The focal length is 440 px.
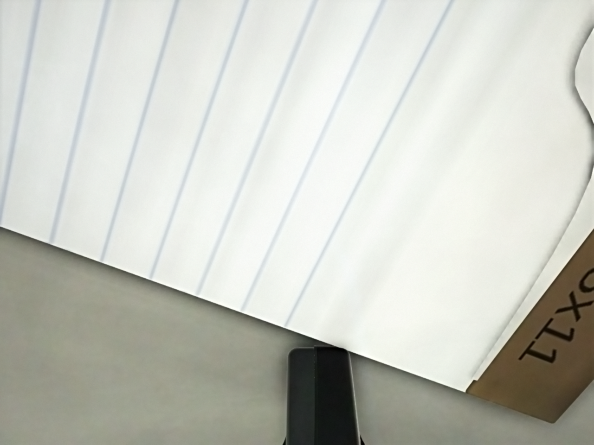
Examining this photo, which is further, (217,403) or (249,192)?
(217,403)

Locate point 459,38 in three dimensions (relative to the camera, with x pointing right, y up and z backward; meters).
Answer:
(0.023, 0.026, -0.062)

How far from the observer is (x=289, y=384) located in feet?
0.246

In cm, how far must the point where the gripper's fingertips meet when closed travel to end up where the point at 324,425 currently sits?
2.4

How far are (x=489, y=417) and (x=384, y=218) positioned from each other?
0.061 m

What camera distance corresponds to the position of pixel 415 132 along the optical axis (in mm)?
67

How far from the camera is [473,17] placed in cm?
6.1

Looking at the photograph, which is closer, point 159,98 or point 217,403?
point 159,98

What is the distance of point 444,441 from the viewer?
0.103 m

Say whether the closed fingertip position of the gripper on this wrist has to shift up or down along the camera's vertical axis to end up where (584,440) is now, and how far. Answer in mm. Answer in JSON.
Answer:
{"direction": "down", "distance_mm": 18}

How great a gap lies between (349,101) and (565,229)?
0.043m

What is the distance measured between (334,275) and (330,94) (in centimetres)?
3.1

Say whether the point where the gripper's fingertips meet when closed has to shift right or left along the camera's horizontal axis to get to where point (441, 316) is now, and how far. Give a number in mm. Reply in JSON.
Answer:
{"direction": "right", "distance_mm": 23}

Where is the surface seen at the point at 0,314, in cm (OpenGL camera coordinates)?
(-5.9, -1.8, -8.7)

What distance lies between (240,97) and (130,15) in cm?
1.8

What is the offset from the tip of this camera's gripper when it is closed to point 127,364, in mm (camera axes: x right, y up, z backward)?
(-40, 3, -3)

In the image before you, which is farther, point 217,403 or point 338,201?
point 217,403

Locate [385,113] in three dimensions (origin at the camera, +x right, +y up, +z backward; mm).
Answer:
(13, 17, -66)

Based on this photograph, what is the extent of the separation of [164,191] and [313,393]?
0.041 m

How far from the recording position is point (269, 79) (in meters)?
0.064

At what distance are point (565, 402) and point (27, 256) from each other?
0.362 ft

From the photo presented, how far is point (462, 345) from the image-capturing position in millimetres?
83

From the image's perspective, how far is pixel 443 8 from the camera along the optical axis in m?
0.060

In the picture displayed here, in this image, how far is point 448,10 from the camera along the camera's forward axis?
0.199 ft

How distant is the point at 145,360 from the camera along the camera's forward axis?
92 millimetres
